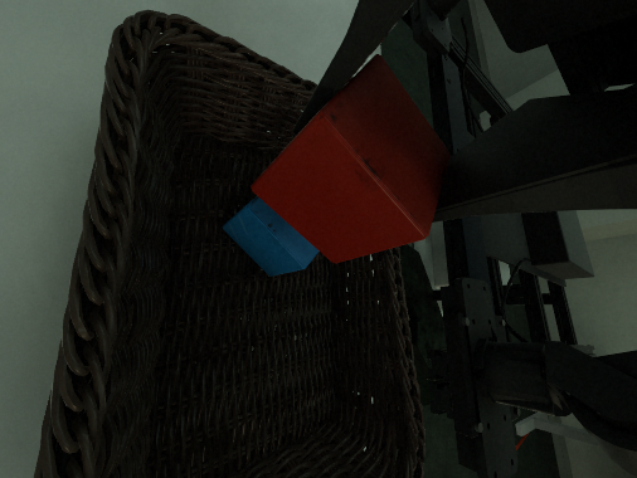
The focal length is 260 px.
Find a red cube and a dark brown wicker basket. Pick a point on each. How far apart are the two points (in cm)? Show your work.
Red cube: pixel (348, 186), depth ≈ 7.8 cm
Dark brown wicker basket: pixel (116, 455), depth ≈ 10.1 cm
Gap in the image plane ≈ 13.6 cm
Depth gap = 10.1 − 7.8 = 2.3 cm
Distance = √(gap in the image plane² + depth gap²) = √(13.6² + 2.3²) = 13.8 cm
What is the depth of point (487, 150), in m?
0.095
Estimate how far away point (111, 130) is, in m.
0.110
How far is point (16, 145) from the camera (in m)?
0.162
